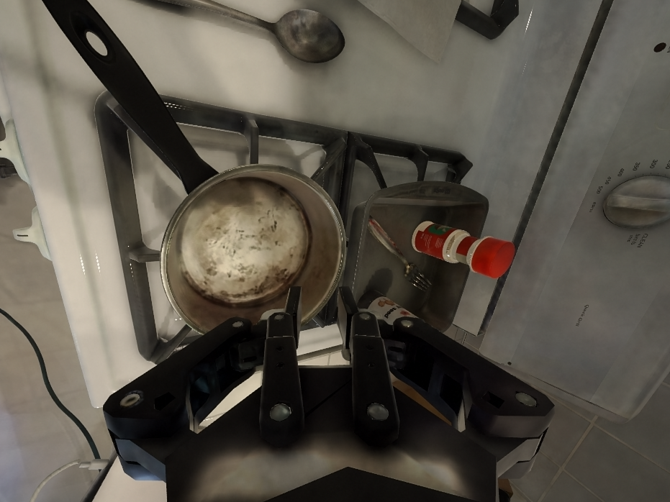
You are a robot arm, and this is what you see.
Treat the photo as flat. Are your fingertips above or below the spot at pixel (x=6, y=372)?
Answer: The fingertips appear above the spot at pixel (x=6, y=372) in the photo.
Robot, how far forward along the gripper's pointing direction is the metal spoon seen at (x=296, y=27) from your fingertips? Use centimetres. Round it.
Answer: 15 cm ahead.
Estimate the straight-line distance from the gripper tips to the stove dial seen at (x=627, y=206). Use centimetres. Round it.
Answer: The gap is 35 cm.
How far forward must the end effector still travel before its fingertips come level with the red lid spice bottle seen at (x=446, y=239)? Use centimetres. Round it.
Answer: 17 cm forward.
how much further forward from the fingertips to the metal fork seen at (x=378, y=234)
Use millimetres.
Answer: Close to 181 mm.
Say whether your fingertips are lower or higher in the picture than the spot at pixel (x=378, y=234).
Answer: The fingertips are lower in the picture.
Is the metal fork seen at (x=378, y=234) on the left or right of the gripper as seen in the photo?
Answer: Easy: right.
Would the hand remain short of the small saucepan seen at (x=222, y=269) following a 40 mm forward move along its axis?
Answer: yep
